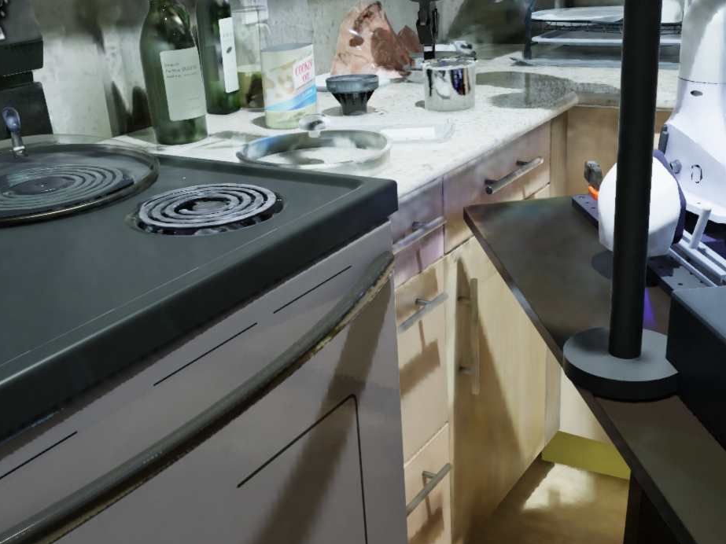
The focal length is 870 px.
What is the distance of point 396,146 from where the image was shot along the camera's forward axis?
1.33 meters

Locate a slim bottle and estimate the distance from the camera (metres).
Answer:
(221, 72), 1.607 metres

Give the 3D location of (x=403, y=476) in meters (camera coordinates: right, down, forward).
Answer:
(0.050, 0.253, 1.083)

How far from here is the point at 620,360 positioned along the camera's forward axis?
0.79 m

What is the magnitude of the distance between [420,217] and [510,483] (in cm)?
71.8

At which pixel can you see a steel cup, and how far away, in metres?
(460, 74), 1.511 metres

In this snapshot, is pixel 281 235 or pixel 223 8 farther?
pixel 223 8

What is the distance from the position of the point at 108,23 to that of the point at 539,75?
877 millimetres

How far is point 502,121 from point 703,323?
0.79 meters

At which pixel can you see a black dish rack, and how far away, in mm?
(528,43), 2000 mm

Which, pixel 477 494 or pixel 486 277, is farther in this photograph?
pixel 477 494

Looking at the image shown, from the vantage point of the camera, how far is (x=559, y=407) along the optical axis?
1.91 meters

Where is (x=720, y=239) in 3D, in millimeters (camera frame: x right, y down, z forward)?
(414, -38, 1018)

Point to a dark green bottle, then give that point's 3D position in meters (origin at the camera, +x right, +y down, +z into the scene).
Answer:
(177, 52), at (-0.292, -0.346, 1.373)

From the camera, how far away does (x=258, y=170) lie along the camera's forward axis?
1045mm

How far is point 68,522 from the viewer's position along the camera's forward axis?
0.56 metres

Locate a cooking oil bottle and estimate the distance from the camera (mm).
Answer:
(276,13), 1404 mm

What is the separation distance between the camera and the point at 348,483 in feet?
3.19

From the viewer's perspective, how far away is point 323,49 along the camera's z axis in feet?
6.52

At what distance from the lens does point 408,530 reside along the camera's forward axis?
1.37 metres

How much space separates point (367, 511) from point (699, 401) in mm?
436

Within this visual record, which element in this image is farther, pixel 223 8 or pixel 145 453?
pixel 223 8
